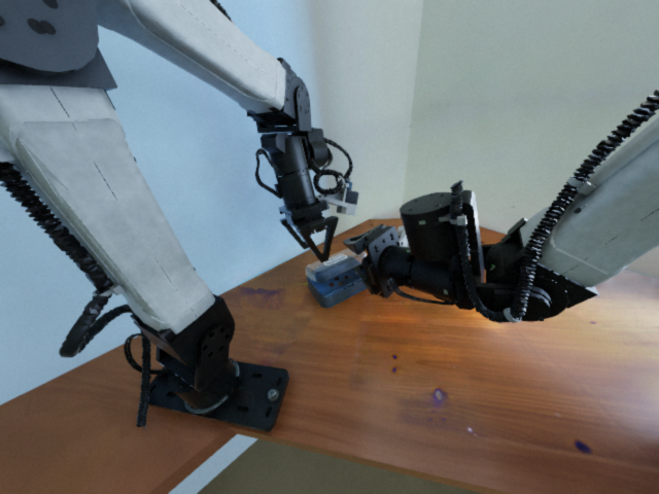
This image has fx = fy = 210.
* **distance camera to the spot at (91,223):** 0.143 metres
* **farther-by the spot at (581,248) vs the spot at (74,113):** 0.036 metres
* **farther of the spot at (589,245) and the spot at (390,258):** the spot at (390,258)
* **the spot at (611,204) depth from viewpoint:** 0.143 metres
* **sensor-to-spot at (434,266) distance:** 0.246 metres
